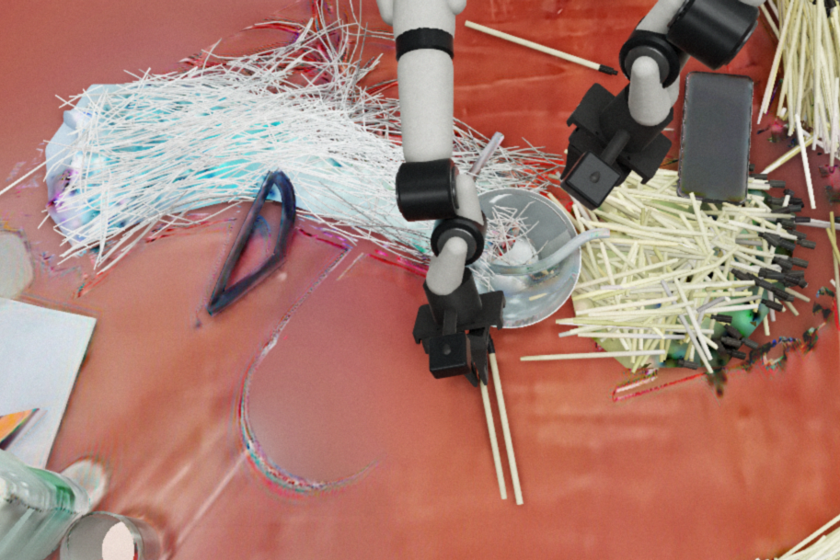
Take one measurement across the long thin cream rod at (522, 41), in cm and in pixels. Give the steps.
Real size ≈ 20.5 cm
Endpoints: (465, 22), (617, 73)
Size in the image = √((617 - 465)² + (73 - 22)²) = 160 px
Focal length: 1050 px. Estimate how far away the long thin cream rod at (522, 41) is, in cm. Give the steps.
Depth = focal length · real size / size in the image = 1050 · 20.5 / 160 = 134.5 cm
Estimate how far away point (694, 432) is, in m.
1.228
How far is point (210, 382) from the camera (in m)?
1.311
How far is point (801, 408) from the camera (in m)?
1.219
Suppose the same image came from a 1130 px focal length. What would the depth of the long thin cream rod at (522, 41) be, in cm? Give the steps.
Depth = focal length · real size / size in the image = 1130 · 20.5 / 160 = 144.8 cm
